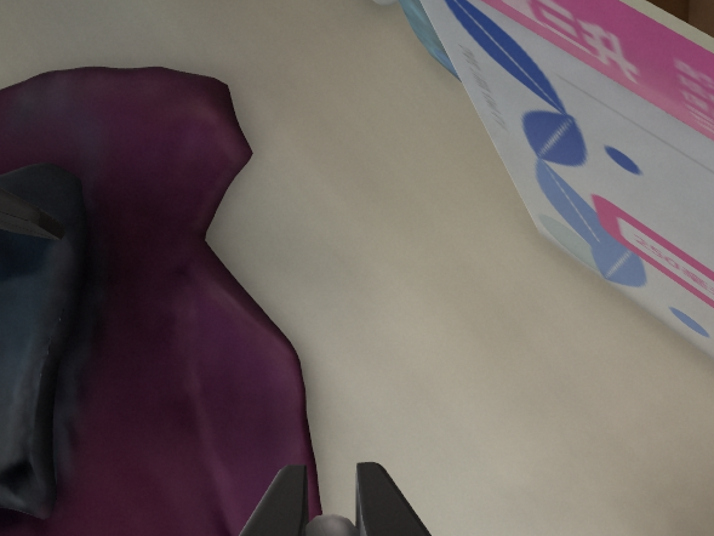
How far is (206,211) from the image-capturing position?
19.22 inches

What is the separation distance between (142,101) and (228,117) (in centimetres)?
5.6

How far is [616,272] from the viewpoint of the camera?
0.372 metres

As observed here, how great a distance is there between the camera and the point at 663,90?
0.534 ft

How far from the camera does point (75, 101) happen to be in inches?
20.99

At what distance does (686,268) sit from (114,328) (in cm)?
30.6

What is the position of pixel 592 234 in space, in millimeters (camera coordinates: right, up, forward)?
(88, 13, 343)

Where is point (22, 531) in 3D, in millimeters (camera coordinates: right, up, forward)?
(-173, -136, 472)

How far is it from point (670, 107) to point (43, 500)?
0.388 m

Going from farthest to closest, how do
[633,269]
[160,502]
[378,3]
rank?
[378,3], [160,502], [633,269]

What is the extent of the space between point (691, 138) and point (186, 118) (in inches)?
13.32

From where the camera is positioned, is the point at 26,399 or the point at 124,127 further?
the point at 124,127

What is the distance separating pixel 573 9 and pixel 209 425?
332 millimetres

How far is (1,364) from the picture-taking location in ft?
1.523

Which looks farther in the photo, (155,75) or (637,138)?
(155,75)

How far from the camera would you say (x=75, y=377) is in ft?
1.571

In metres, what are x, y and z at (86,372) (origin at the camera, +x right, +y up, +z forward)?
(-0.142, -0.055, 0.478)

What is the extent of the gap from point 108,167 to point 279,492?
42.2 cm

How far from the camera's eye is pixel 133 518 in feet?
1.476

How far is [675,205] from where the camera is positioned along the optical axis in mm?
237

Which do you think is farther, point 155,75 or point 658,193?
point 155,75

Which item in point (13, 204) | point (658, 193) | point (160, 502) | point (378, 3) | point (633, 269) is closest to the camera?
point (13, 204)

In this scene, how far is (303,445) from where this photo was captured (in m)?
0.431
